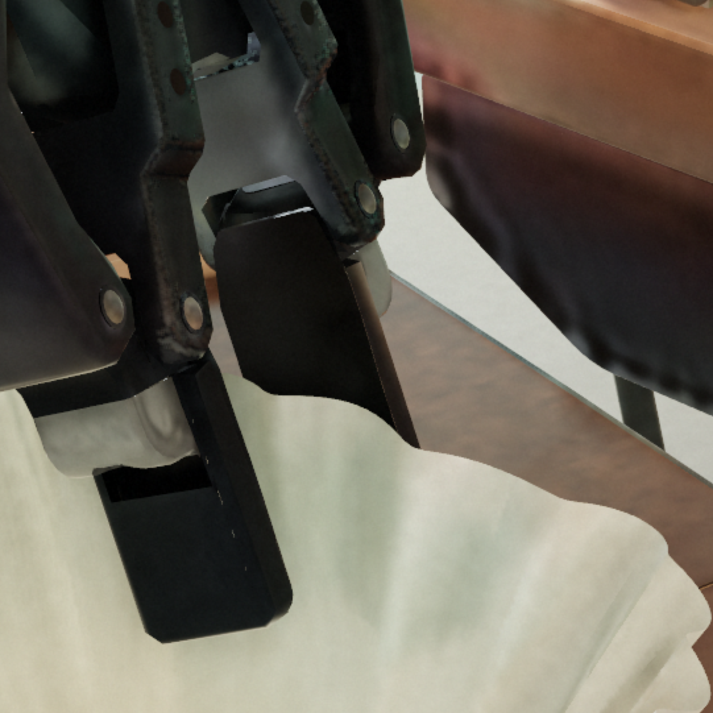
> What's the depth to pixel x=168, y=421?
43.8 cm
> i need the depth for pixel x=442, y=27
70.9 cm
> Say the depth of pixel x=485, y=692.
47.3 cm
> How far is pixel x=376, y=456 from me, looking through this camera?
47.0 cm
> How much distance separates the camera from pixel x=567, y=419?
59.1 cm
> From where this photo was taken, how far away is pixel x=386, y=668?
47.8 cm
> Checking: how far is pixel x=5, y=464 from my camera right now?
50.4 cm
